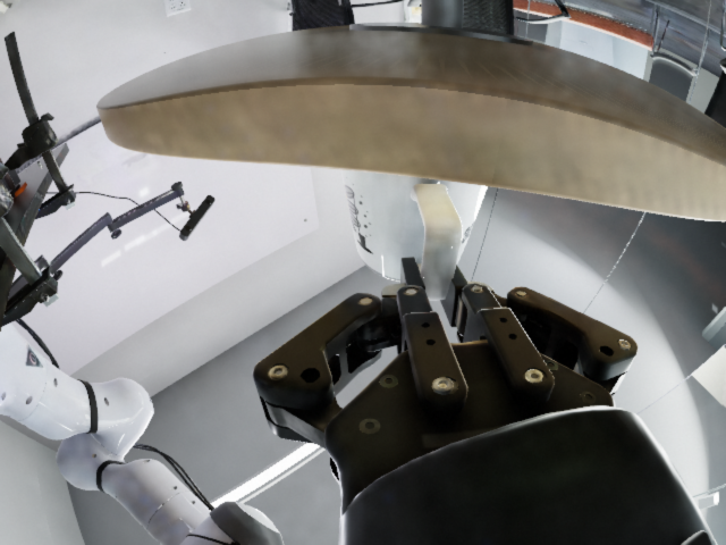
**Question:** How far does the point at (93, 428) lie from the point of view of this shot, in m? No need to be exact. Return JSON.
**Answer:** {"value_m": 0.32}

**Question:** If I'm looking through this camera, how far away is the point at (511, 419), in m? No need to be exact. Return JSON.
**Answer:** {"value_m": 0.07}

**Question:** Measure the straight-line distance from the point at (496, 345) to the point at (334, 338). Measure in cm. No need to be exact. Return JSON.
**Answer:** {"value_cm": 5}

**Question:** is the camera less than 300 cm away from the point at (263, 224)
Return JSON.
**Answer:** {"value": true}

